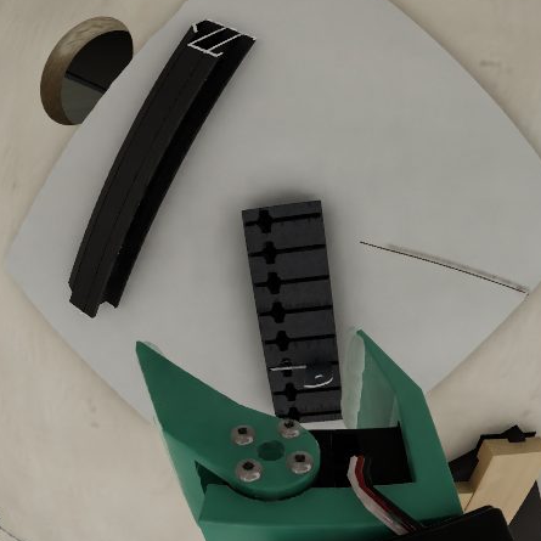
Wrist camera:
Prompt: Give an estimate of the distance between the black profile near (187, 94) and the black slotted holder near (298, 293).
A) 4.3 inches
B) 3.0 inches
Response: A)

Prompt: Relative to the camera, is point (533, 478) nearer than point (378, 429)?
A) Yes
B) No
Response: B)

Prompt: Check: the black slotted holder near (298, 293) nearer than 20 inches to camera?
A) No
B) Yes
Response: B)

Prompt: Is the black profile near (187, 94) nearer the camera than point (337, 388) is?
A) No
B) Yes
Response: B)

Prompt: need distance point (533, 478) to point (378, 429)
A) 20.0 inches
B) 8.7 inches
C) 13.2 inches
Response: B)

Prompt: I need the actual distance from point (435, 131) to point (337, 388), not the on-screen one.
A) 3.6 inches
B) 5.7 inches
C) 2.2 inches
Response: B)

Prompt: Is point (131, 311) nearer the camera than point (435, 131), or is it the reverse?
A) point (131, 311)
B) point (435, 131)
Response: B)

Prompt: how far away is point (313, 348) from the camera in this shot
A) 22.1 inches
B) 10.2 inches
C) 15.1 inches
D) 7.0 inches
Response: D)

